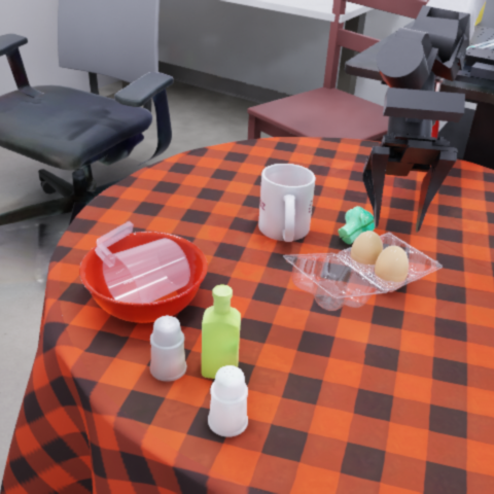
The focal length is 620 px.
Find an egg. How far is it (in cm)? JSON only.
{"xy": [386, 263], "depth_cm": 84.0}
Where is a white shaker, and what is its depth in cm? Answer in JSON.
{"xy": [228, 393], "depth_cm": 62.2}
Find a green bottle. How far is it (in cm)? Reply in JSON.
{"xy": [223, 348], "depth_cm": 69.0}
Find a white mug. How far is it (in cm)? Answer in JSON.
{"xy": [292, 193], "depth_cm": 92.2}
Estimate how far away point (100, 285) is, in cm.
83.1
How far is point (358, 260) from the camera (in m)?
0.880
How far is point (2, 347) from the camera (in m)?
1.801
